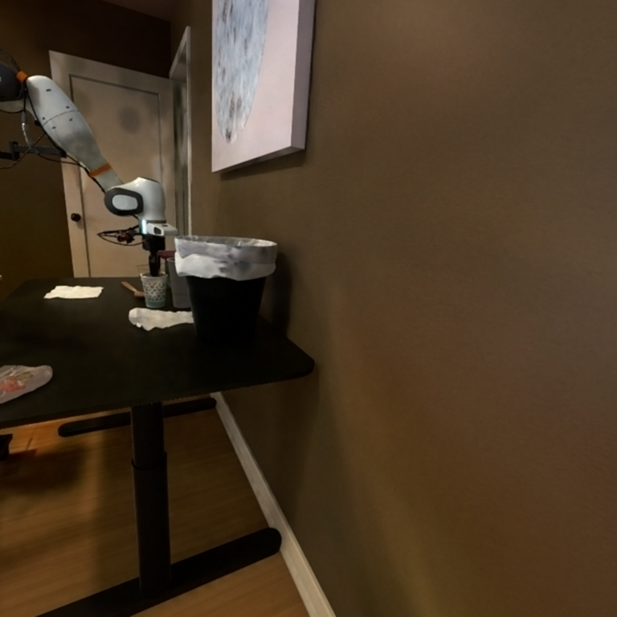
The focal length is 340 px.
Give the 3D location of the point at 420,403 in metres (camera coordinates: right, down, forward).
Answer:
(0.188, 0.159, 0.568)

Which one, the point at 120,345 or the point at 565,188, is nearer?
the point at 565,188

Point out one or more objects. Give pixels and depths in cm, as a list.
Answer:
- lined trash bin [193, 256]: 83.1 cm
- canvas [242, 131]: 116.8 cm
- crumpled white tissue [161, 321]: 106.6 cm
- patterned paper cup [157, 300]: 121.0 cm
- candy packet [30, 376]: 66.5 cm
- flat white napkin [59, 289]: 133.5 cm

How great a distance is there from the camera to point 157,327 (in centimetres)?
102.8

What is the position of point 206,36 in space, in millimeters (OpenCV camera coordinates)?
(-511, -1367, 1706)

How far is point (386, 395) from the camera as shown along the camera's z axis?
64.3 centimetres

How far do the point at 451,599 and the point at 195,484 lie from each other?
3.562 ft

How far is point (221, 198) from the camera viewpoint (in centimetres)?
163.2

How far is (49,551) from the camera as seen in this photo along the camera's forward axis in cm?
104.9

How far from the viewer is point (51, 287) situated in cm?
137.0

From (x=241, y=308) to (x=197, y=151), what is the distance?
158.1 centimetres

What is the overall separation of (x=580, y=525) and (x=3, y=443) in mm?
1766

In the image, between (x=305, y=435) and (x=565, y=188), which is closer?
(x=565, y=188)

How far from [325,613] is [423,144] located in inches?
43.93

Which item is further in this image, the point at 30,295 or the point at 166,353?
the point at 30,295

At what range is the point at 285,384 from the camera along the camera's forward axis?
1.07 metres

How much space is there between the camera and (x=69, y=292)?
51.40 inches

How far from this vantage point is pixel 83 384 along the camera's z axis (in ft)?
2.24
